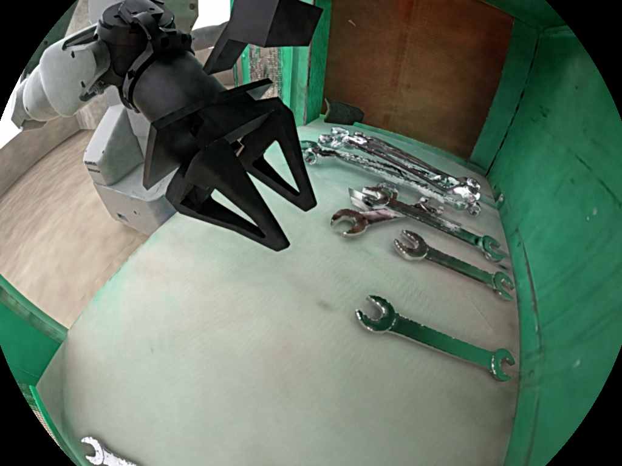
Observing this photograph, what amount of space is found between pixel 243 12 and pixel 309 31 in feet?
0.128

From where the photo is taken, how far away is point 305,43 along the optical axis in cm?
9.0

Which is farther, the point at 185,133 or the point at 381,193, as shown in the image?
the point at 381,193

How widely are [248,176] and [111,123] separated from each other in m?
0.842

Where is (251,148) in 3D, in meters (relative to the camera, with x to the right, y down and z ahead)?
(-0.046, -0.066, 0.166)

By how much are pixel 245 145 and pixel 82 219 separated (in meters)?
1.333

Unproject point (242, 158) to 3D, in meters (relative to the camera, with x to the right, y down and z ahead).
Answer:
(-0.057, -0.062, 0.177)

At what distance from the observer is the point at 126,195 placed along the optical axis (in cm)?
52.2

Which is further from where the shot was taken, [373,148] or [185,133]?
[373,148]

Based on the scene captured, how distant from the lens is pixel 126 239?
2.366 feet

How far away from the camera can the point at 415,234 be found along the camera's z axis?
8.30 inches

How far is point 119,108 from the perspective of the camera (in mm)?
519

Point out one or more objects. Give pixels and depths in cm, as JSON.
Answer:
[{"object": "open ended spanner", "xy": [487, 240], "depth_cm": 21.4}, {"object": "wrench", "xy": [403, 326], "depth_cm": 14.8}]

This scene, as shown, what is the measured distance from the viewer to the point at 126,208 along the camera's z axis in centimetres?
58.2

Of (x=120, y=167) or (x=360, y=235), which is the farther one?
(x=120, y=167)

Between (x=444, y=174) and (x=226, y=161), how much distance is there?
310mm

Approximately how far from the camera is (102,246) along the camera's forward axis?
2.255ft

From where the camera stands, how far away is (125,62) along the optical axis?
9.7cm
